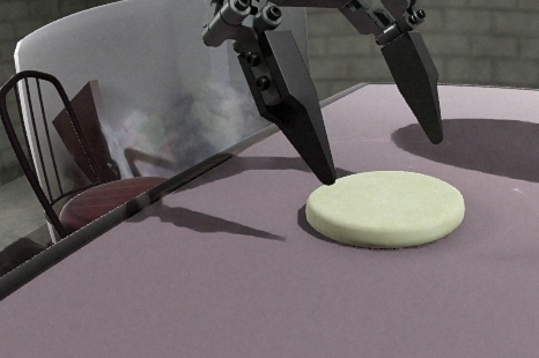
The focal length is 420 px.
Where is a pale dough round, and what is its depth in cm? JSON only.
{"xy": [347, 203], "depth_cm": 18.2}
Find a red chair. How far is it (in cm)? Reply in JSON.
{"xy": [76, 214], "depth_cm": 106.6}
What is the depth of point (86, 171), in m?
1.426
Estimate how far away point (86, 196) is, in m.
1.186
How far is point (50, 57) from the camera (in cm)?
133.9
